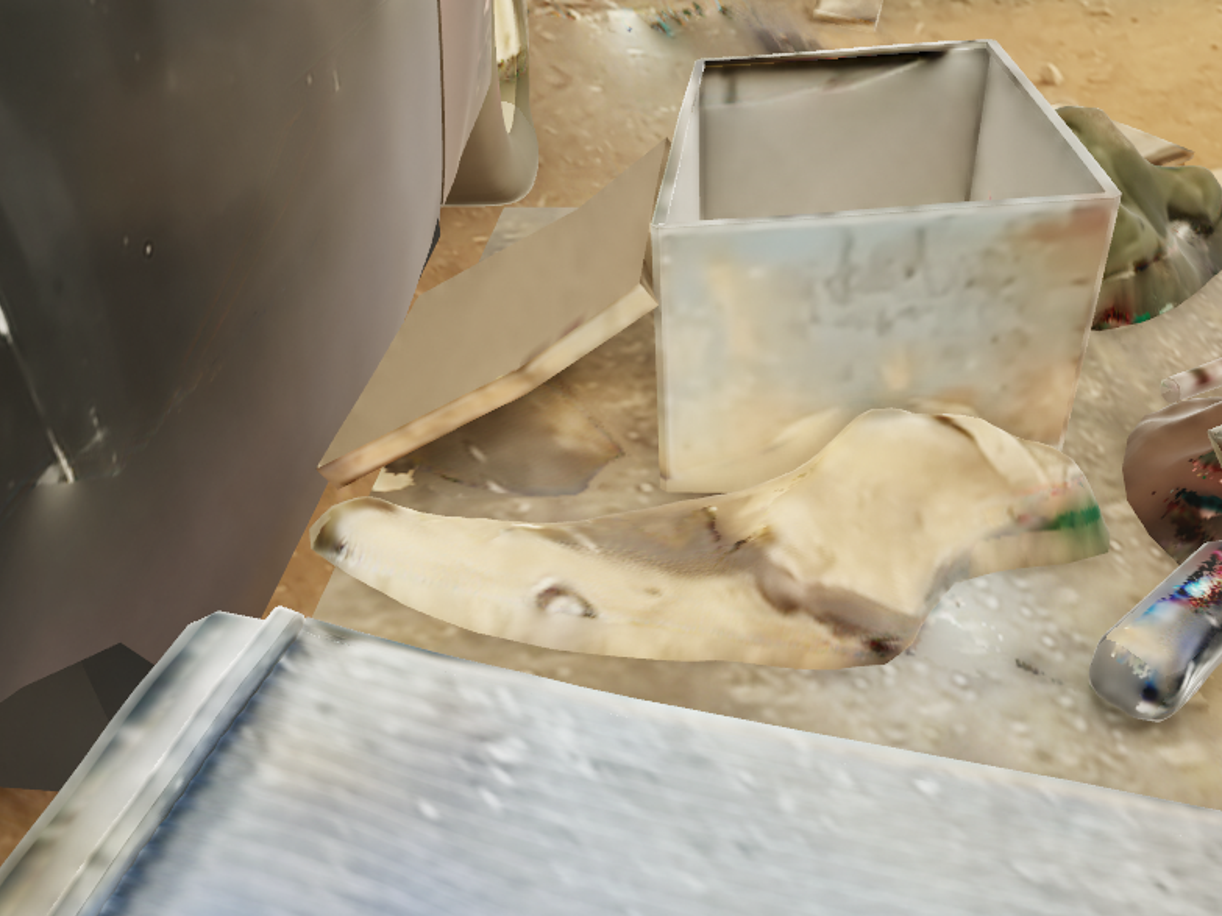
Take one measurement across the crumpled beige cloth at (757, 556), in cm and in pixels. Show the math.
Physical size ≈ 32.9 cm
Endpoints: (426, 614), (1095, 499)
Size in the image = √((1095 − 426)² + (614 − 499)²) = 679 px
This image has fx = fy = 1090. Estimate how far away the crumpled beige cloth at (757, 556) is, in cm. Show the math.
Depth = focal length × physical size / size in the image = 1090 × 32.9 / 679 = 52.8 cm
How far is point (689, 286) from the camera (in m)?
0.525
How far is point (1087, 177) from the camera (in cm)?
51.4
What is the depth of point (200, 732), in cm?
39.8
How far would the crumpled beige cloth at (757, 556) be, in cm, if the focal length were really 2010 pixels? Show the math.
Depth = focal length × physical size / size in the image = 2010 × 32.9 / 679 = 97.4 cm
